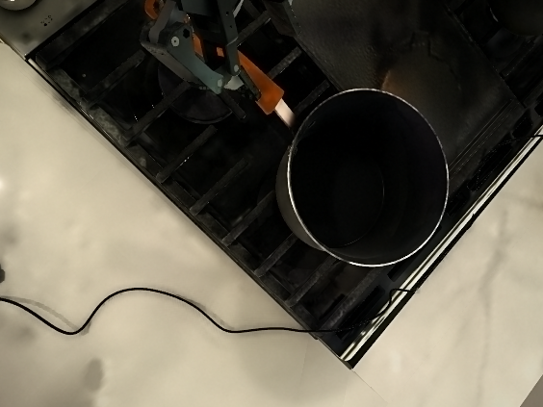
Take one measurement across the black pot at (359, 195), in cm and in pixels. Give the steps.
Actual span ≈ 17.9 cm
Opposite edges: (309, 245), (352, 89)
Span in pixels = √((352 - 309)² + (245 - 89)²) = 162 px
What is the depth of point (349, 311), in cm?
57.9
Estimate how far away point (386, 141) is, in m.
0.535
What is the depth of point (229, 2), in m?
0.273
